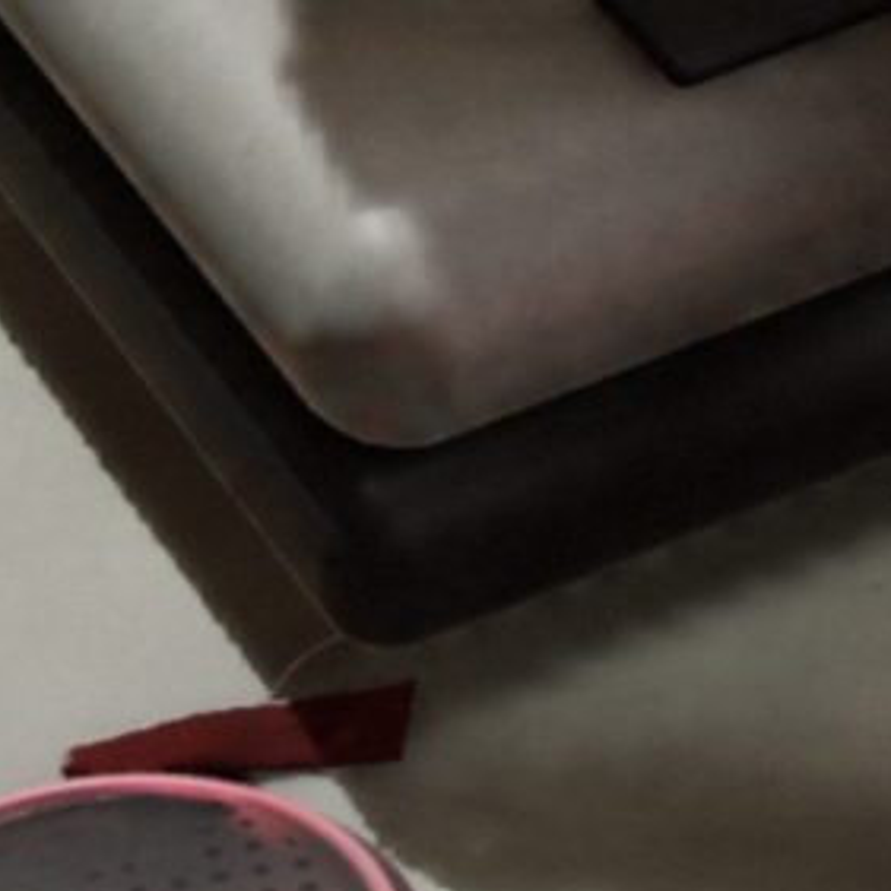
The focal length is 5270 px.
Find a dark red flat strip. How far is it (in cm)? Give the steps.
Location: (214, 746)
Edges: (60, 771), (408, 719)
Size in pixels = sqrt((408 - 60)^2 + (771 - 719)^2) = 352 px
Actual size ≈ 11.5 cm
Depth = focal length * actual size / size in pixels = 5270 * 11.5 / 352 = 172.2 cm
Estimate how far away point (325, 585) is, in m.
1.66
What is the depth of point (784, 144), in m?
1.62
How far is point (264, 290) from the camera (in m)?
1.63
